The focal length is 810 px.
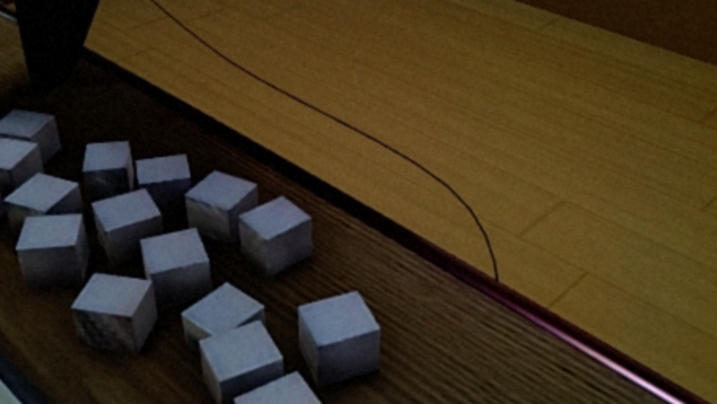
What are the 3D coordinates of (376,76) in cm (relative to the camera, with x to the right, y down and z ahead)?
(4.2, -29.2, 188.0)

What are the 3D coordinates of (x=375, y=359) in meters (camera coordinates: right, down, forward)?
(0.003, 0.028, 0.147)

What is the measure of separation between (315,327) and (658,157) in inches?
62.70

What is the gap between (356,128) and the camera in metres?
1.687

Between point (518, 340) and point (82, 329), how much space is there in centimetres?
8.1

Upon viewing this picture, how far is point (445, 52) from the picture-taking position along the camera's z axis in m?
1.989

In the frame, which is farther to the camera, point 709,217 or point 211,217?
point 709,217

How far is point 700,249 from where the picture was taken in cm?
138.2

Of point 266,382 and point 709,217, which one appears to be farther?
point 709,217

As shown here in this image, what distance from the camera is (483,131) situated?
1.686 metres

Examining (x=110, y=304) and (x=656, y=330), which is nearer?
(x=110, y=304)

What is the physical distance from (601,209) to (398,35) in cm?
81.4

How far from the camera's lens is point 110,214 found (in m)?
0.169

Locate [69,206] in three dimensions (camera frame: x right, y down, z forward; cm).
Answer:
(-6.3, 0.1, 17.7)

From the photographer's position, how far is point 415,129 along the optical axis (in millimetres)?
1686

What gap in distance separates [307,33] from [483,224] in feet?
2.837

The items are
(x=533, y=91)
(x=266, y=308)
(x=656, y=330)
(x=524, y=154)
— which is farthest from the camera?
(x=533, y=91)

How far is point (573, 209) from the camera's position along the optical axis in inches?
57.75

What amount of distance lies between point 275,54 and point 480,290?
185.1 cm

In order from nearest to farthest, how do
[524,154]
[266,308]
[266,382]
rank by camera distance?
[266,382] < [266,308] < [524,154]

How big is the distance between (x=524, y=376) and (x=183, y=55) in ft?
6.223

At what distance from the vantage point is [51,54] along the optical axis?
180 millimetres

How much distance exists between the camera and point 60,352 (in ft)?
0.494
